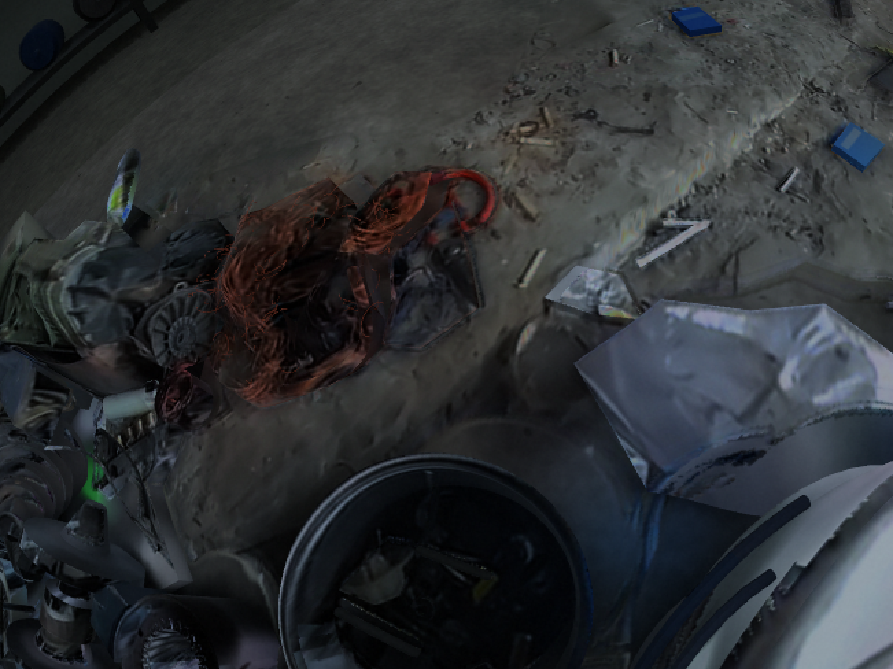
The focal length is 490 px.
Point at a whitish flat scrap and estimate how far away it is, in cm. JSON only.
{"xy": [580, 285], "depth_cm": 39.5}
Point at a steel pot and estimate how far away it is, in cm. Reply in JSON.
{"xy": [328, 657], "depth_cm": 24.3}
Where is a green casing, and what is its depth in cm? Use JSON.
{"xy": [103, 300], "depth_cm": 37.2}
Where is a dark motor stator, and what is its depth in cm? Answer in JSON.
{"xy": [180, 658], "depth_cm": 27.9}
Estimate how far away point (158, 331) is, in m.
0.43
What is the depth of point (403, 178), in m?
0.45
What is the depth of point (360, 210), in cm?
44.6
